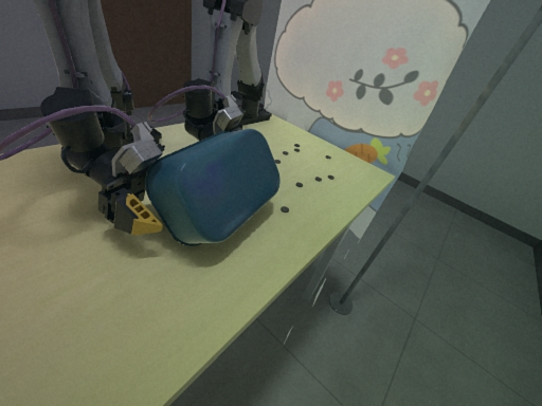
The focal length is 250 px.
- camera depth of point [286, 166]: 717 mm
- the blue storage box located at [182, 196] depth: 337 mm
- farther of point [262, 333] and point [236, 195]: Point [262, 333]
- the blue storage box located at [182, 196] → point [101, 379] length: 219 mm
- point [273, 241] distance from lens: 476 mm
- closer one (point [289, 328], point [101, 379]): Point [101, 379]
